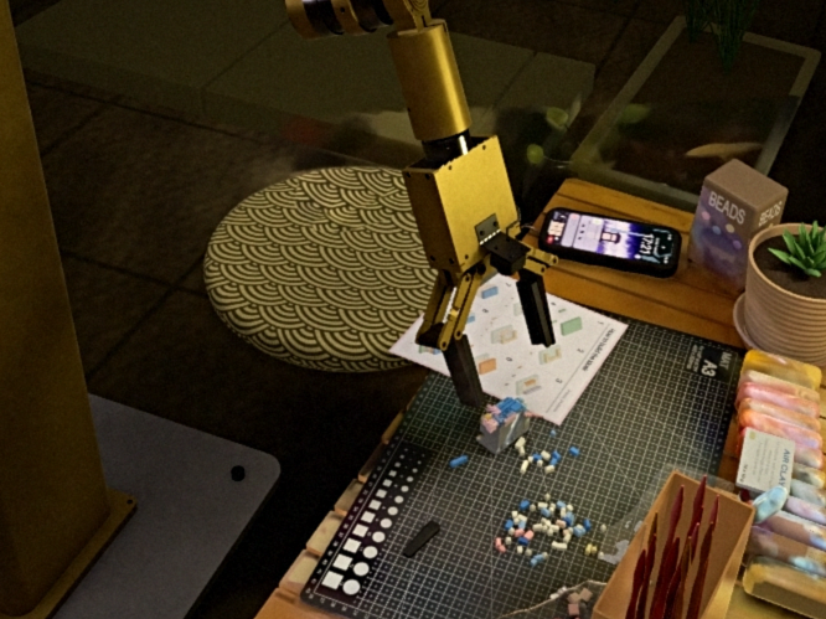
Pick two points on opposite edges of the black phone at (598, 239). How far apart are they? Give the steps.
True size: about 19.0 cm
Edge pixels: (522, 225), (679, 255)
Size in pixels = sqrt((679 - 522)^2 + (255 - 225)^2) = 160 px
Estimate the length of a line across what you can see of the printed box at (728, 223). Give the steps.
True size: about 13.0 cm
Edge pixels: (705, 268), (757, 171)
Size in pixels = sqrt((757 - 705)^2 + (268 - 171)^2) = 110 px
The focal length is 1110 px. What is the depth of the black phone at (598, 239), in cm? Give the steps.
Depth = focal length * true size / size in pixels = 1110 * 19.0 / 160 = 131.8 cm
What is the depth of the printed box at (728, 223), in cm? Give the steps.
Depth = focal length * true size / size in pixels = 1110 * 13.0 / 110 = 131.2 cm
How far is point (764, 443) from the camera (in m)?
1.033
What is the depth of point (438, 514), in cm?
99.1
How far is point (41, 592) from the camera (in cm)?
116.3
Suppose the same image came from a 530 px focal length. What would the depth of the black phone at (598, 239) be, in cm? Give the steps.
Depth = focal length * true size / size in pixels = 530 * 19.0 / 160 = 62.9 cm
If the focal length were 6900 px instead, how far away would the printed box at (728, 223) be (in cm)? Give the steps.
Depth = focal length * true size / size in pixels = 6900 * 13.0 / 110 = 815.5 cm
